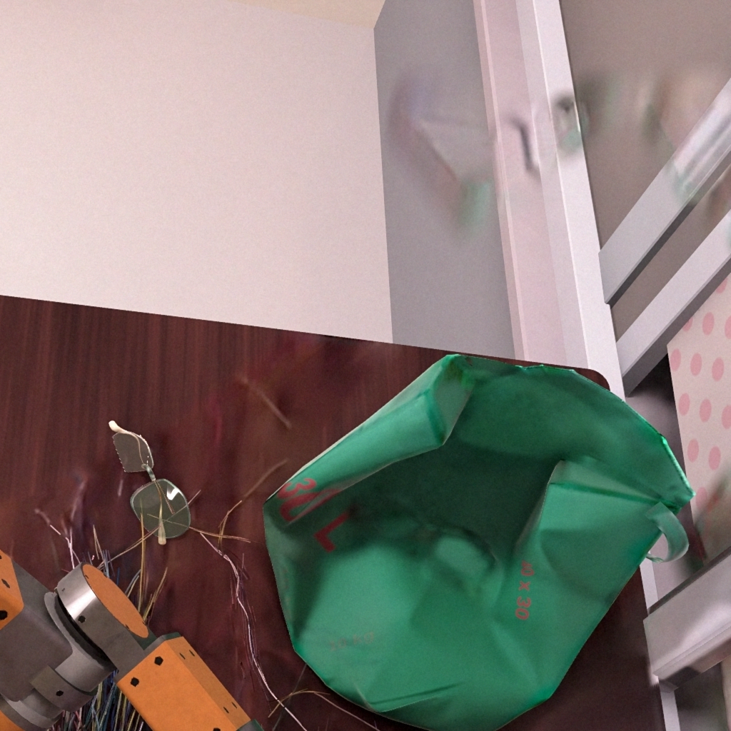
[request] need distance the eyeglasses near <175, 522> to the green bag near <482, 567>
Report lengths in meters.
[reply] 0.3 meters
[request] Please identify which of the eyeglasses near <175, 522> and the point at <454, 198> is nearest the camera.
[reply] The eyeglasses near <175, 522>
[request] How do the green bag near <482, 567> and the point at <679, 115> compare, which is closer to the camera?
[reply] The green bag near <482, 567>
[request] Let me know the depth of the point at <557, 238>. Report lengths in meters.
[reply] 1.6 meters
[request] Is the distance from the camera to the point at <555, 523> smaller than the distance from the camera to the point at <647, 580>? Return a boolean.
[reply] True
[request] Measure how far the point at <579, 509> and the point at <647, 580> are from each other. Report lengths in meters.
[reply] 0.3 meters
